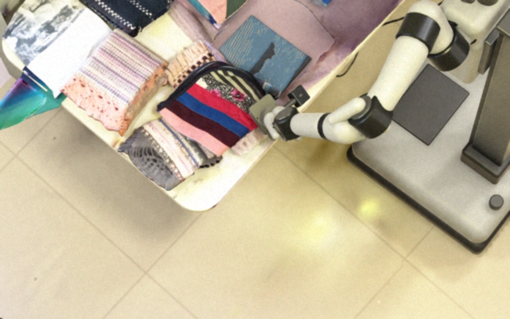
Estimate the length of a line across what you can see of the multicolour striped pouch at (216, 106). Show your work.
True span ≈ 23.6 cm
Edges: (185, 136), (251, 74)
Span in pixels = √((251 - 185)² + (136 - 74)²) = 91 px
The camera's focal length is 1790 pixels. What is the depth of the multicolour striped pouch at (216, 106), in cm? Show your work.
Depth = focal length · true span / span in pixels = 1790 · 23.6 / 91 = 464.2 cm
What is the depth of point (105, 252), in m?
5.259
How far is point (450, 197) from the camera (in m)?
5.063
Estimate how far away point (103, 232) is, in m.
5.276
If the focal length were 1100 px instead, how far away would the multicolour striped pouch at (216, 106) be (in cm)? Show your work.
Depth = focal length · true span / span in pixels = 1100 · 23.6 / 91 = 285.3 cm
